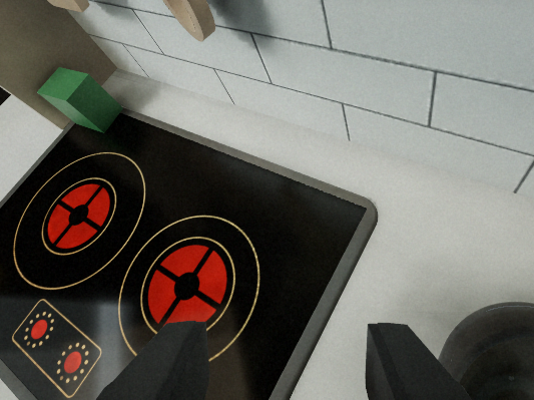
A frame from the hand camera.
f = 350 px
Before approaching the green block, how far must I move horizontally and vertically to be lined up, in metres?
0.166 metres to the left and 0.082 metres up to line up with the green block.
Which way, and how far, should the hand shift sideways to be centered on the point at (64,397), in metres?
Best guess: 0.127 metres to the left.
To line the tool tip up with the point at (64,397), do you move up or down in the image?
It's down.
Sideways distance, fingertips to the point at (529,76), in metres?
Estimate: 0.087 metres to the right.
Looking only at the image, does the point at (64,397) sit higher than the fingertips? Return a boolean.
False.
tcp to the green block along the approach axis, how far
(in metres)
Roughly 0.173 metres.
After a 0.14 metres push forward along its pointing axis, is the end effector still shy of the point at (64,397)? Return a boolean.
False
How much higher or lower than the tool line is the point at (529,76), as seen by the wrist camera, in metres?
That's 0.086 metres up, gripper frame.
